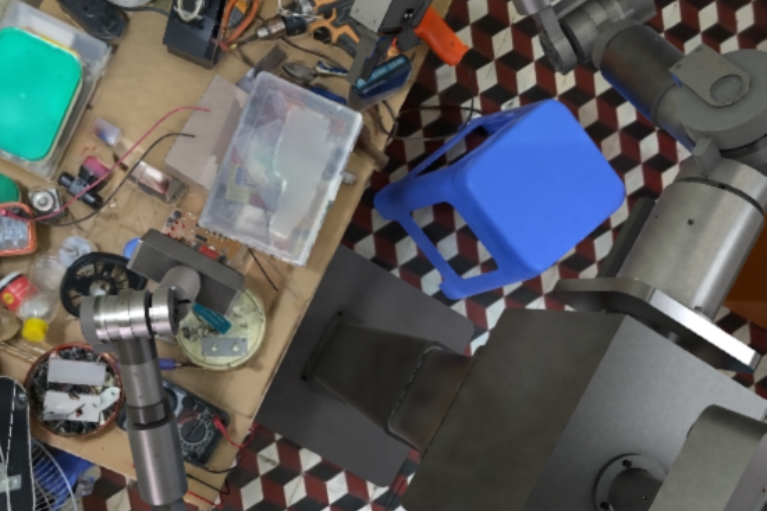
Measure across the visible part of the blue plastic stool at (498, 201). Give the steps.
True span ≈ 45.8 cm
Endpoints: (427, 258), (585, 133)
Span in pixels = √((585 - 427)² + (258 - 133)²) = 201 px
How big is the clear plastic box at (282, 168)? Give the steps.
True span ≈ 24.3 cm
Endpoints: (251, 247), (313, 93)
Span in pixels = √((313 - 251)² + (247 - 93)²) = 166 px
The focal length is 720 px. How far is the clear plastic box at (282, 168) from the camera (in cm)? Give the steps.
Distance = focal length × true span / span in pixels = 720 × 24.3 / 166 = 105.4 cm
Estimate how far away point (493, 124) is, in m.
1.789
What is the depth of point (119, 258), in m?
1.094
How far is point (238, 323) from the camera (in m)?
1.163
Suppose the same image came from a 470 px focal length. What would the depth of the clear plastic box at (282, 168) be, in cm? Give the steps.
Distance = focal length × true span / span in pixels = 470 × 24.3 / 166 = 68.8 cm
